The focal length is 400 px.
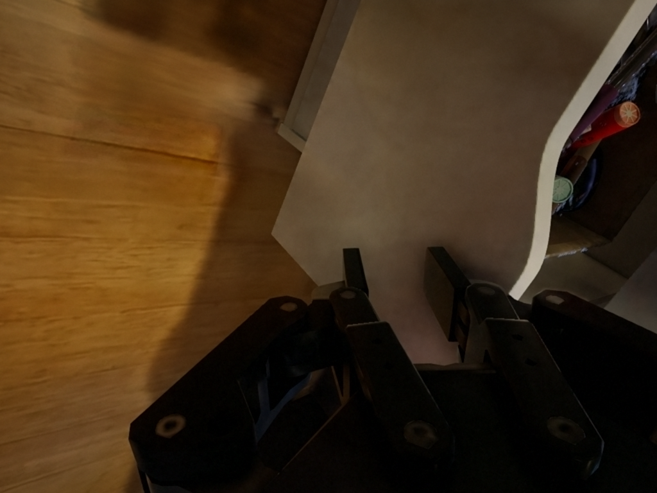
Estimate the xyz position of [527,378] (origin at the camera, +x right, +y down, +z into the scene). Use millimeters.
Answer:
(41, 27, 82)

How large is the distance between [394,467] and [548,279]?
0.377 m

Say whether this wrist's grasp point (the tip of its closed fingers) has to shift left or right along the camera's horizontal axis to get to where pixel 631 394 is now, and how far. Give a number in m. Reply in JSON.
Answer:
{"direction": "right", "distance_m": 0.054}

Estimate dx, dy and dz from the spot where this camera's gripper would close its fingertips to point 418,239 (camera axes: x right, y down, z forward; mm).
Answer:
(14, -13, 11)

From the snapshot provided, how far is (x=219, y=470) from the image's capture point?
0.245ft

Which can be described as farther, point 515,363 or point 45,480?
point 45,480

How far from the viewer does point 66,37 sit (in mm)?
407

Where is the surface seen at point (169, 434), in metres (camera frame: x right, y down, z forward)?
(-0.030, 0.035, 0.075)

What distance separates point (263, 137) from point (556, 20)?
509mm

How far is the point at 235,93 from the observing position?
1.783 ft

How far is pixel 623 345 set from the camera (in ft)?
0.328

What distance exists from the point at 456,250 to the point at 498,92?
0.209 feet

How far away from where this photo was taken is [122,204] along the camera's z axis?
542 mm

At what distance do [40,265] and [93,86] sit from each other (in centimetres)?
24.7

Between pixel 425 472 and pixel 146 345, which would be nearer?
pixel 425 472

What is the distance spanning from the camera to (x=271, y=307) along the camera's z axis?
0.118m

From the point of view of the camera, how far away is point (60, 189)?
0.486 m

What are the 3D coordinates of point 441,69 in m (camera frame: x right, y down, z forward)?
(0.049, -0.077, 0.173)

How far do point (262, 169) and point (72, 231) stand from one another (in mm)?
279

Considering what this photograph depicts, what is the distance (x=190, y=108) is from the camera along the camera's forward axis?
0.520m

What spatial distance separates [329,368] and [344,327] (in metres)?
1.157

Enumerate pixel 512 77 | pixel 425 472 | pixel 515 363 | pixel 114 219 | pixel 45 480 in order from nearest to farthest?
pixel 425 472 < pixel 515 363 < pixel 512 77 < pixel 114 219 < pixel 45 480

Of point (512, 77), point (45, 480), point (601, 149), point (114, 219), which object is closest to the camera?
point (512, 77)

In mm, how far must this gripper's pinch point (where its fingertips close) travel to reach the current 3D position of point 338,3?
467

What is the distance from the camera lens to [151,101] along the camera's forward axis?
48.8cm

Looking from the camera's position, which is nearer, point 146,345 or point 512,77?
point 512,77

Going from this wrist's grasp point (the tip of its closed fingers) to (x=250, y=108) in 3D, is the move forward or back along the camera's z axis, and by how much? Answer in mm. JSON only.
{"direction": "forward", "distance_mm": 399}
